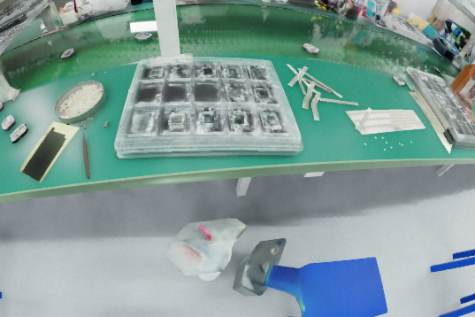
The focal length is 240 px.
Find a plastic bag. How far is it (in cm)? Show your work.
Location: (202, 251)
Opposite edges: (182, 271), (232, 218)
Span in pixels = sqrt((232 - 182)^2 + (271 - 218)^2) = 73 px
True span: about 18.8 cm
Depth = focal length * true span / span in pixels = 240 * 18.8 / 73 = 61.8 cm
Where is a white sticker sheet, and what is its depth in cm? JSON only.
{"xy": [363, 120], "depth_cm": 41.6}
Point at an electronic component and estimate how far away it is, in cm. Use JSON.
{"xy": [271, 125], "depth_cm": 35.7}
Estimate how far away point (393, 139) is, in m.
0.401
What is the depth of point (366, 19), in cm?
77.0
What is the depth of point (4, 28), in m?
0.415
